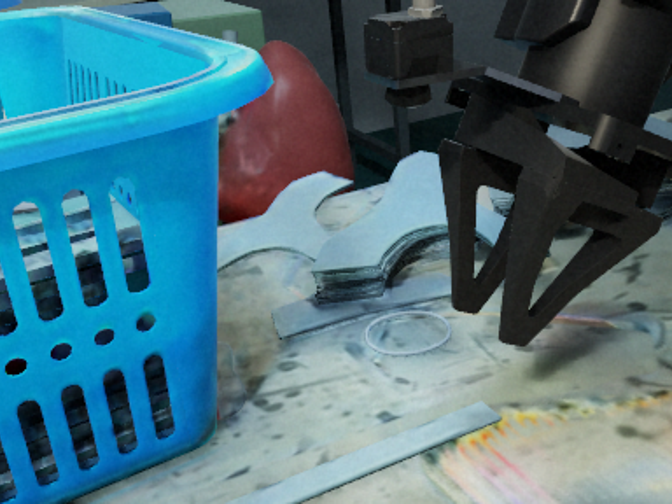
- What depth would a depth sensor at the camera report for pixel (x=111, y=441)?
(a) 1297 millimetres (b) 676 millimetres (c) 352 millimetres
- (c)
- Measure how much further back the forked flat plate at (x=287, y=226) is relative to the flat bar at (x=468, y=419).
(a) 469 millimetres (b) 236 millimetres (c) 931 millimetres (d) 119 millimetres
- (b)
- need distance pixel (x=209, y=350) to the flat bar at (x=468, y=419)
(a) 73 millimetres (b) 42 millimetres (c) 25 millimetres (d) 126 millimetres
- (d)
